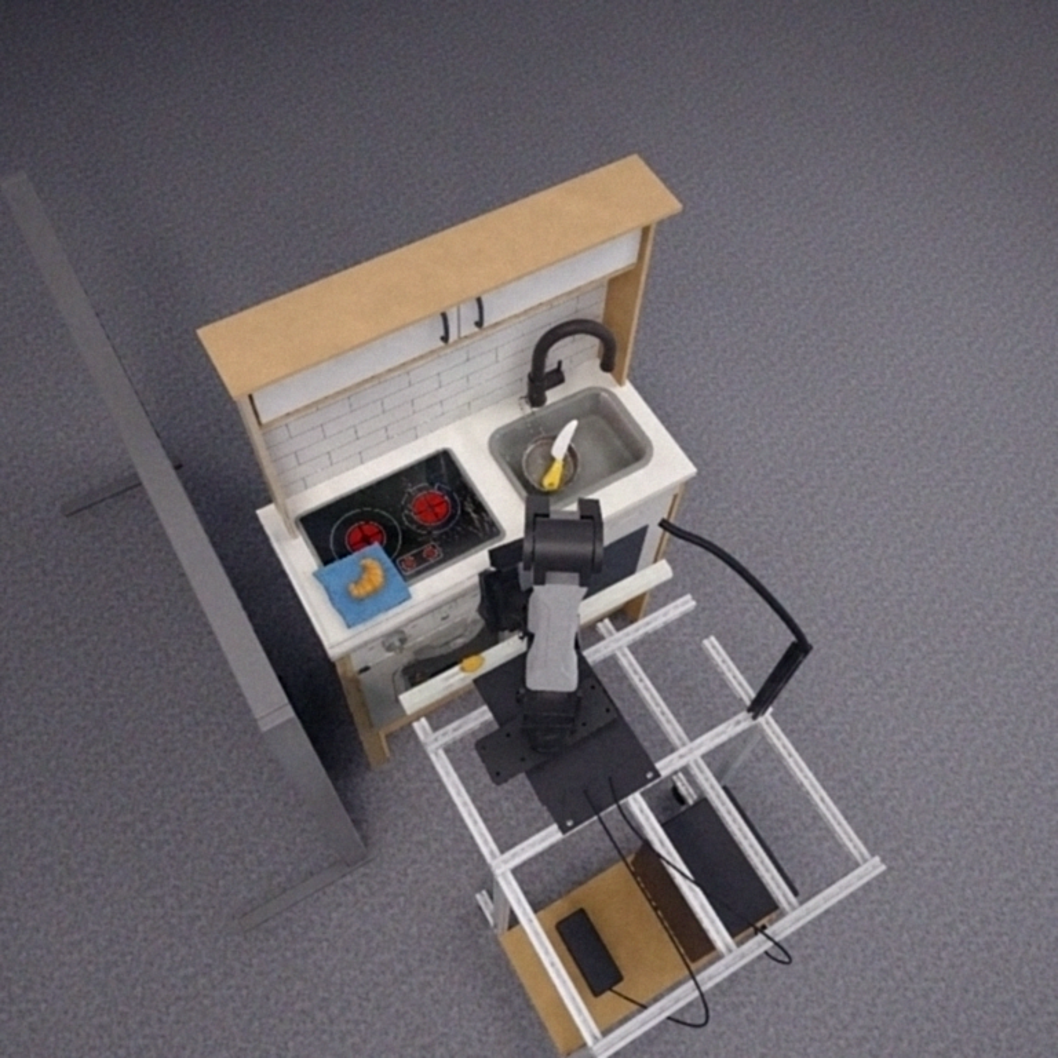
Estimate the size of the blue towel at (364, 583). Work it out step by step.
Physical size ≈ 10.9 cm
Edges: (330, 602), (395, 567)
Size in pixels = √((395 - 330)² + (602 - 567)²) = 74 px
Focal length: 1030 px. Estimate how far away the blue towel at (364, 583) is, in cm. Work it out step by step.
Depth = focal length · physical size / size in pixels = 1030 · 10.9 / 74 = 151.7 cm
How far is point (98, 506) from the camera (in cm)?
234.6
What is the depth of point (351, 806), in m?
2.043
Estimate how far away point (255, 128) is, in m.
2.947
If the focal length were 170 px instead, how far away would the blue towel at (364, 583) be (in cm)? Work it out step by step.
Depth = focal length · physical size / size in pixels = 170 · 10.9 / 74 = 25.0 cm
